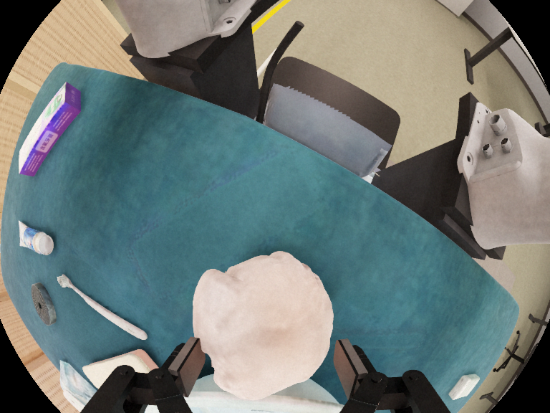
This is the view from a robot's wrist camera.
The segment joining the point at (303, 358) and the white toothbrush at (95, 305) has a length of 275 millimeters.
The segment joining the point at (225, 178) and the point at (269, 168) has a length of 44 millimeters.
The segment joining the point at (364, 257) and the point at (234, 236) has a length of 132 millimeters.
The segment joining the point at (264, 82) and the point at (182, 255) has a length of 315 millimeters.
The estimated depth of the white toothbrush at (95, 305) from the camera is 179 millimeters.
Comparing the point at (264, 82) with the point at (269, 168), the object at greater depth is the point at (264, 82).
